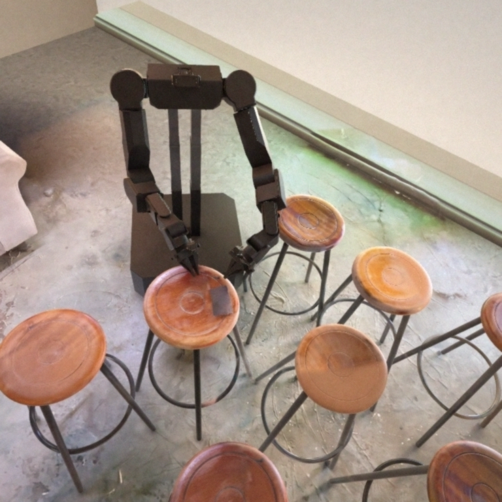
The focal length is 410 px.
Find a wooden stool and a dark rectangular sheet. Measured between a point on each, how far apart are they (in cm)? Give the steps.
Wooden stool: at (348, 359), depth ≈ 135.7 cm
Dark rectangular sheet: at (222, 308), depth ≈ 142.4 cm
Difference in the image plane ≈ 45.5 cm
Depth difference = 142.4 - 135.7 = 6.7 cm
Distance = √(difference in the image plane² + depth difference²) = √(45.5² + 6.7²) = 46.0 cm
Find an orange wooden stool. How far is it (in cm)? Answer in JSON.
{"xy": [168, 302], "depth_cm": 141.7}
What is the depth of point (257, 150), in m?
1.582
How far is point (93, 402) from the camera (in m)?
1.916
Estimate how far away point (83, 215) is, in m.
2.616
